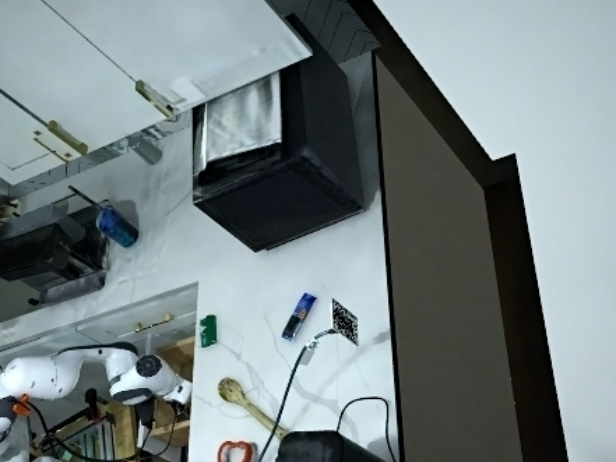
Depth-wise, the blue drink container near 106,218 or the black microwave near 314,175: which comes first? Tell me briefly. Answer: The black microwave is nearer the lens.
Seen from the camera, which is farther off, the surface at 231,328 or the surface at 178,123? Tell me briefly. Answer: The surface at 178,123, it's more distant.
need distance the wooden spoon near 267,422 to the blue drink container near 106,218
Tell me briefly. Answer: Close to 0.96m.
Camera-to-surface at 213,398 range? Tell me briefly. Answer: The depth is 2.61m.
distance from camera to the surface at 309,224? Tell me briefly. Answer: The surface at 309,224 sits about 2.65m away.
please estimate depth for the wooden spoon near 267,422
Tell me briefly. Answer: The depth is 2.46m.
